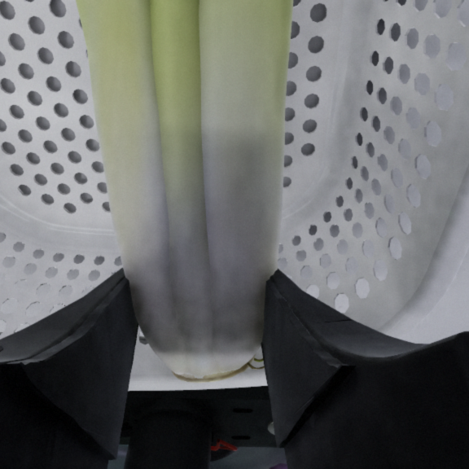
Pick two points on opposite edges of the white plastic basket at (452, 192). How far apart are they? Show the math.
True span ≈ 11.5 cm
Edges: (402, 337), (418, 9)
Apparent span = √((418 - 402)² + (337 - 9)²) = 328 px
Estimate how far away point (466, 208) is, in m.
0.120
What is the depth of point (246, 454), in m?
0.382
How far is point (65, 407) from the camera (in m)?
0.076
